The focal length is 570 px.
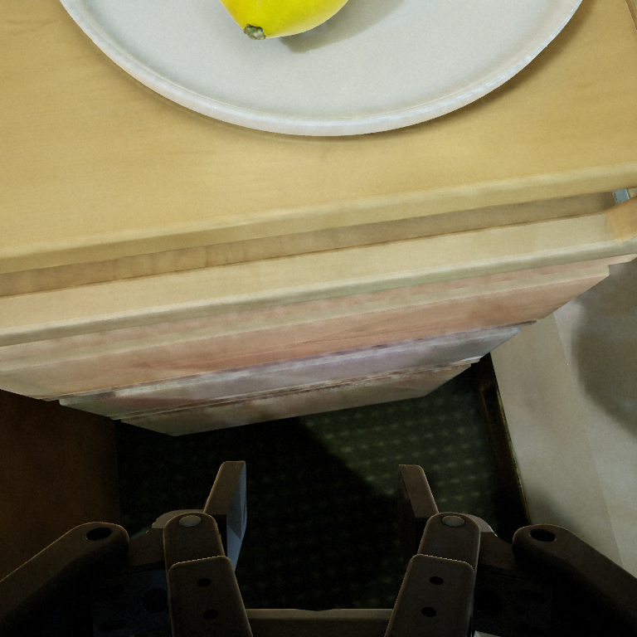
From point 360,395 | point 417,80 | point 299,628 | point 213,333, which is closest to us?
point 299,628

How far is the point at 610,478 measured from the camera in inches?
22.66

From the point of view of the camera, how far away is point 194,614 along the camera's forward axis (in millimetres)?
93

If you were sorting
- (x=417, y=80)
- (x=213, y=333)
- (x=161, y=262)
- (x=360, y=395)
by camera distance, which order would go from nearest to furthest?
(x=417, y=80) < (x=161, y=262) < (x=213, y=333) < (x=360, y=395)

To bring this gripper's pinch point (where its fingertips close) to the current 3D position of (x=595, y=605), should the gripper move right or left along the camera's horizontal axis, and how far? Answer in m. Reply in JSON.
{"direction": "right", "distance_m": 0.049}

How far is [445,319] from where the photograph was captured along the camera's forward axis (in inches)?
15.33

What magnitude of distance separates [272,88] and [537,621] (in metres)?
0.217

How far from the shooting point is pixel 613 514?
579mm

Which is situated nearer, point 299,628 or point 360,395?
point 299,628

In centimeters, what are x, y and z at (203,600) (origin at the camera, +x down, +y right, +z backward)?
(4.7, -1.9, -9.6)

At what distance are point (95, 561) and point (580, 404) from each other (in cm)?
59.7

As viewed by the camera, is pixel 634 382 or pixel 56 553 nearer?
pixel 56 553

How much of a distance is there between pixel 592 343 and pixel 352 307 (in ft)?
1.137

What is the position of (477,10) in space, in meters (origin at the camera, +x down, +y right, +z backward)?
(-0.141, 0.073, -0.262)

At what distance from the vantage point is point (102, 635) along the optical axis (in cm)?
12.1

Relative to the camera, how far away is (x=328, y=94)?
0.810 ft

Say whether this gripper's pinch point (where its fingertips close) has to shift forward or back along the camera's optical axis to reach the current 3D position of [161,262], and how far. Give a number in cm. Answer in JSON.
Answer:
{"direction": "forward", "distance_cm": 9.3}

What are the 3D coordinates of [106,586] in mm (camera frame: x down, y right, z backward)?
(56, -44, -119)

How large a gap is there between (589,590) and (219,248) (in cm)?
21.2

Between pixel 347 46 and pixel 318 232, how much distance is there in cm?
8.4

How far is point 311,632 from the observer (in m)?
0.097

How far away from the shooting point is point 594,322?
563 millimetres

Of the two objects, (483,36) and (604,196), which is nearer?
(483,36)

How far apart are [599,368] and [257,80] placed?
1.528ft

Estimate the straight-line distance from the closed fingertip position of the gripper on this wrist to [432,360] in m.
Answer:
0.396

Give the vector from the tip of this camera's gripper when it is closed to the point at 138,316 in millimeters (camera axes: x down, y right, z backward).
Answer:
(-54, -84, -85)

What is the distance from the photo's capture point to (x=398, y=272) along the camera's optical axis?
0.269 m
